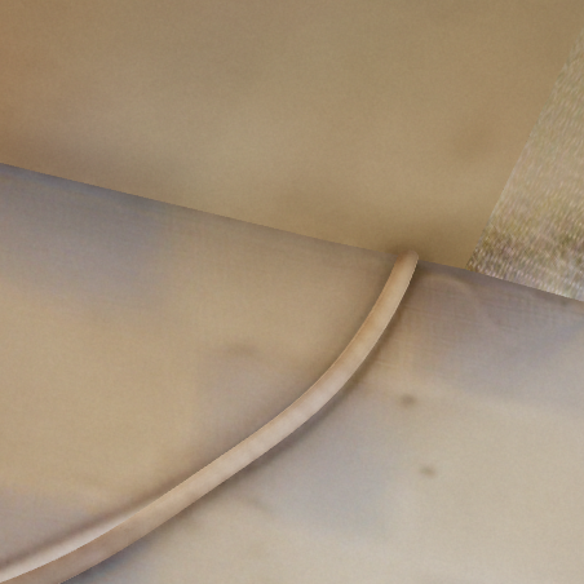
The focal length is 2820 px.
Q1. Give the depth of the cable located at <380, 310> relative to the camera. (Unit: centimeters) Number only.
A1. 92.0

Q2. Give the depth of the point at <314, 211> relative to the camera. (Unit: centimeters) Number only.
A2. 93.3

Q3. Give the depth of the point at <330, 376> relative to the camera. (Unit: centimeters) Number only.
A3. 89.1

